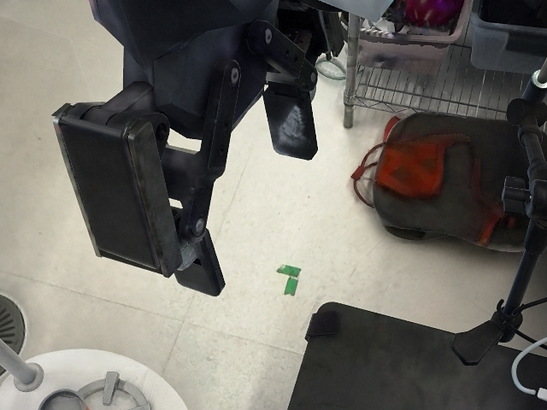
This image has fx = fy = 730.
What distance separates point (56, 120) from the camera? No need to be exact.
9 inches
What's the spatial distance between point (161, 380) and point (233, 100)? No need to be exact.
34 inches
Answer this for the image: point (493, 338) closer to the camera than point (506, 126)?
yes
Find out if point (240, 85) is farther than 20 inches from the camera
no
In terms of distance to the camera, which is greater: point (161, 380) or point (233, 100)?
point (161, 380)
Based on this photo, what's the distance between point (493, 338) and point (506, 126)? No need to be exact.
38 inches
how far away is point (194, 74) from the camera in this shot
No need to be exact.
10 inches
